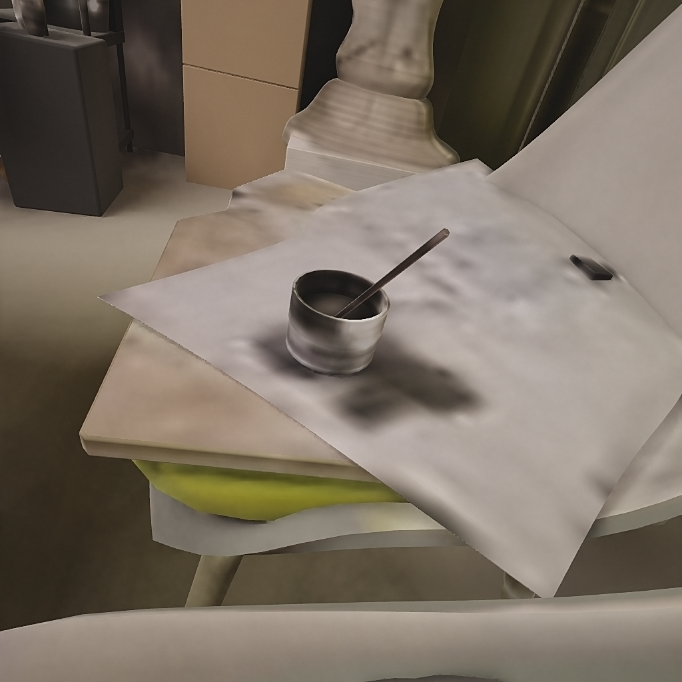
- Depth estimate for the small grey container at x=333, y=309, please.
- Depth: 28.2 cm.
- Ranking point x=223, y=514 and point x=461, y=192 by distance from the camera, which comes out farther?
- The more distant is point x=461, y=192.
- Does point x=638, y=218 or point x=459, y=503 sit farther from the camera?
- It's point x=638, y=218.
